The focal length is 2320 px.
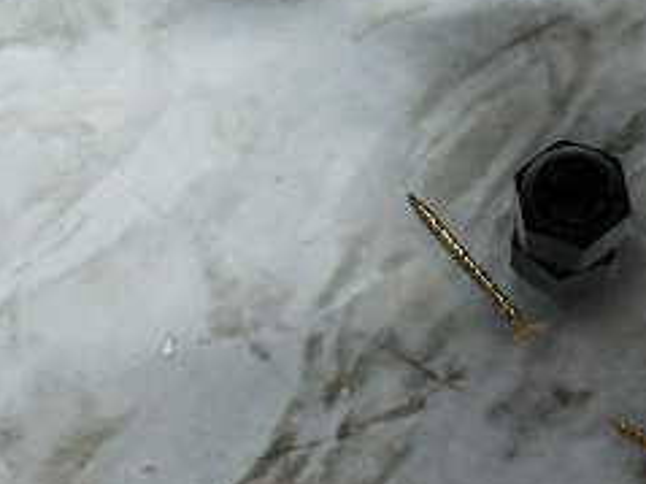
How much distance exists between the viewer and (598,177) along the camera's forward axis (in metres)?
0.447

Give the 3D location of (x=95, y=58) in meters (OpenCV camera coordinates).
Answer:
(-0.047, -0.038, 0.489)

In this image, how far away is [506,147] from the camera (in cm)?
47.7

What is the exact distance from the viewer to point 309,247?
0.469m

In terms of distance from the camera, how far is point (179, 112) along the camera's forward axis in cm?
48.3

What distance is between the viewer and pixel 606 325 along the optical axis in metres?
0.460

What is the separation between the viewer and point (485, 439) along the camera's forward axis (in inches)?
17.74

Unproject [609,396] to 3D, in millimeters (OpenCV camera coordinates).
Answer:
(56, 30, 453)

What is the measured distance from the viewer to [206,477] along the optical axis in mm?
450

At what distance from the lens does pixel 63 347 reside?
0.462m
